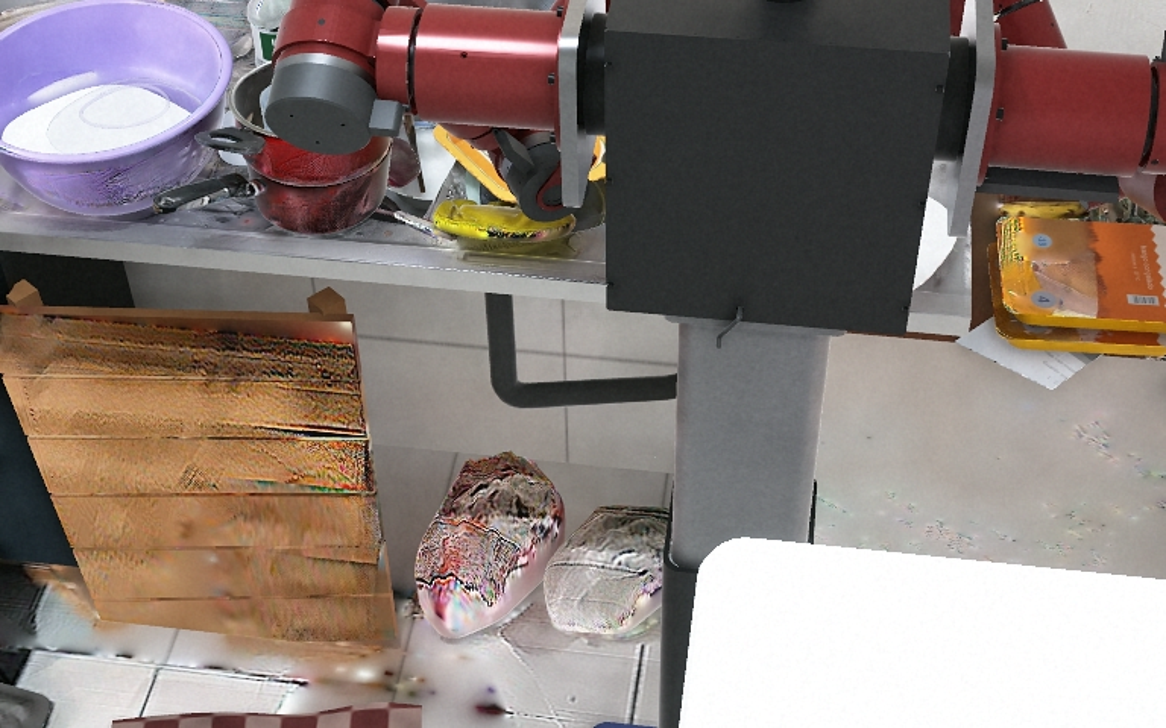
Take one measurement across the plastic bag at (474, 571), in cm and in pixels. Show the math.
Real size ≈ 31.2 cm
Opposite edges: (440, 635), (535, 463)
Apparent size = √((535 − 440)² + (635 − 463)²) = 196 px
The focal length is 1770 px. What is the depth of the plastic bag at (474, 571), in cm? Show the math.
Distance from the camera = focal length × real size ÷ apparent size = 1770 × 31.2 ÷ 196 = 281.8 cm
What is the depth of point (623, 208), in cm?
158.5
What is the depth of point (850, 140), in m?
1.497
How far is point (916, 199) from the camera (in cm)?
153.2
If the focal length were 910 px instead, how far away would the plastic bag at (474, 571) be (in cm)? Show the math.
Distance from the camera = focal length × real size ÷ apparent size = 910 × 31.2 ÷ 196 = 144.9 cm
